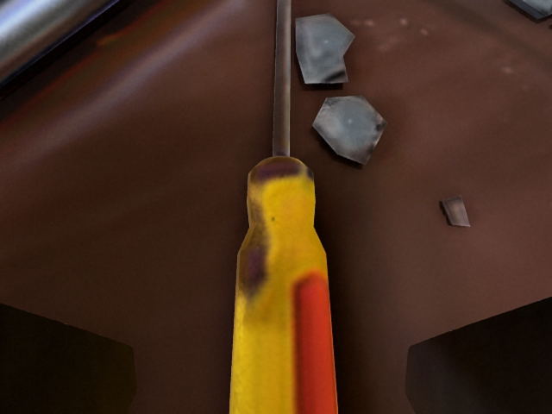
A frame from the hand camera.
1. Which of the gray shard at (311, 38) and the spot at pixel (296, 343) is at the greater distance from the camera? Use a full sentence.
Between the gray shard at (311, 38) and the spot at pixel (296, 343), the object deeper in the scene is the gray shard at (311, 38).
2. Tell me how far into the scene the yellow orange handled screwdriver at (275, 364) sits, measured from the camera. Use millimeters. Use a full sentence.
Looking through the camera, the yellow orange handled screwdriver at (275, 364) is about 78 millimeters away.
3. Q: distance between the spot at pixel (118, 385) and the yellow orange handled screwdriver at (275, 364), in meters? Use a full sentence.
The Euclidean distance from the spot at pixel (118, 385) to the yellow orange handled screwdriver at (275, 364) measures 0.035 meters.
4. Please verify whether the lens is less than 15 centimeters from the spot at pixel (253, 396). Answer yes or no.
Yes
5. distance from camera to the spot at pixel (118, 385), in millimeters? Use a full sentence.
Seen from the camera, the spot at pixel (118, 385) lies at a depth of 62 millimeters.
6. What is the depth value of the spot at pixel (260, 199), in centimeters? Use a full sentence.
The range from the camera to the spot at pixel (260, 199) is 9.8 centimeters.
